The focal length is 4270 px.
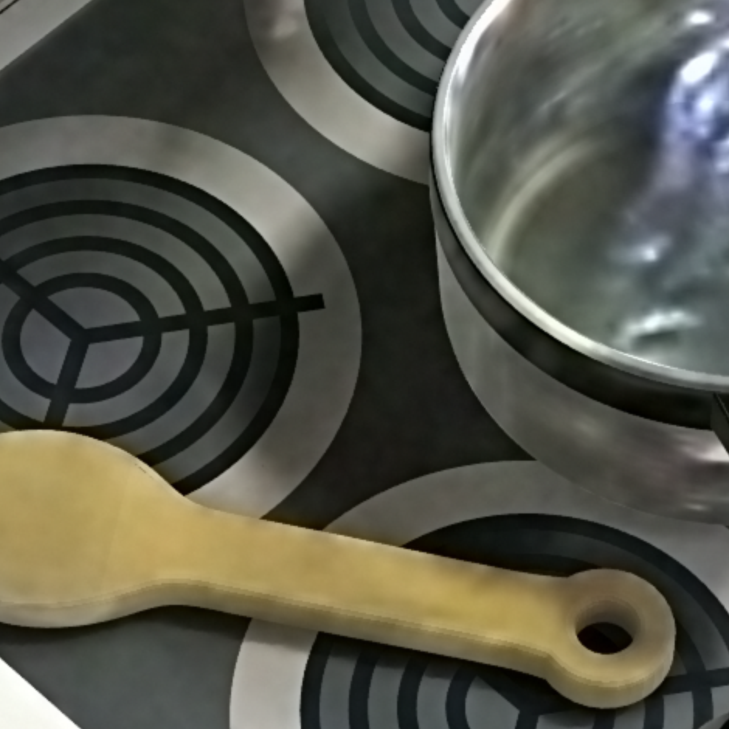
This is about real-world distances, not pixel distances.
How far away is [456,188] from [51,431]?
0.316ft

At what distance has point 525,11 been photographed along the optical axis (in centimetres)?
87.3

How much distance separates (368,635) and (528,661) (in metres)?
0.032

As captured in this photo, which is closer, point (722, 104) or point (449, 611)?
point (449, 611)

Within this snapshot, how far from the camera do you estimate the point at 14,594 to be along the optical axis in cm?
84.3

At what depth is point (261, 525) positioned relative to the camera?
2.788 ft

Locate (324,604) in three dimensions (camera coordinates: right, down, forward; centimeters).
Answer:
(-0.8, 4.7, 83.9)

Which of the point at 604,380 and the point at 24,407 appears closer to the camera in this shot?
the point at 604,380

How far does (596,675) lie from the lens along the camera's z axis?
829mm

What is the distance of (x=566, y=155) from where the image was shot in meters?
0.910

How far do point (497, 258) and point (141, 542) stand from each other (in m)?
0.104

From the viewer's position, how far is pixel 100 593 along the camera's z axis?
84.1 centimetres

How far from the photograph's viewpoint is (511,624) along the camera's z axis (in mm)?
836

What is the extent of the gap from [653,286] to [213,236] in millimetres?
94

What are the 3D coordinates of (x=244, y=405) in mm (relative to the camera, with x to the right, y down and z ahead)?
(-25, 8, 879)

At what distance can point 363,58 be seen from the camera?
93.1 centimetres
